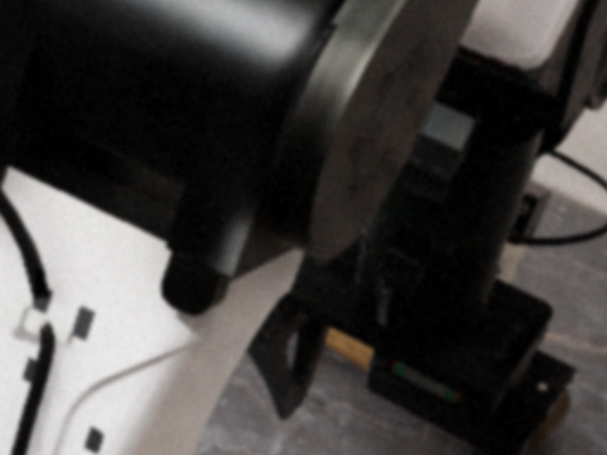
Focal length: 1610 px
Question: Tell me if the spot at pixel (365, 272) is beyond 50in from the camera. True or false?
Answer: false

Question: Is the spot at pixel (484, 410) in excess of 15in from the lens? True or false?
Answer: true

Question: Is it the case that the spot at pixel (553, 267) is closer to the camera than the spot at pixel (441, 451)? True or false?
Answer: false

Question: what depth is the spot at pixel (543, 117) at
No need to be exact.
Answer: 23in

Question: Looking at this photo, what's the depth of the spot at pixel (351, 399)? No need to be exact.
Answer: 34in

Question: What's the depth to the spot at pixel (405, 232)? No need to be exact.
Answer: 25in

